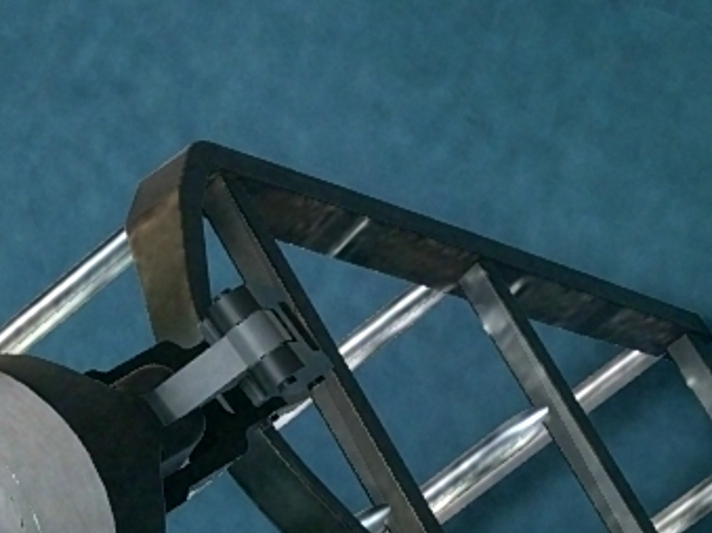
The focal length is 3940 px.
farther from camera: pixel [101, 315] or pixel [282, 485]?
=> Pixel [101, 315]
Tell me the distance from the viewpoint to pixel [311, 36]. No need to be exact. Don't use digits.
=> One hundred fifty-two centimetres
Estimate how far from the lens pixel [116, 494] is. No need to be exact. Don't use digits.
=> Eighty-seven centimetres
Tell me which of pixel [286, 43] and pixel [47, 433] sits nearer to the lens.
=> Pixel [47, 433]
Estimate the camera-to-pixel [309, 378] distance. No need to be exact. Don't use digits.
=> Ninety-five centimetres
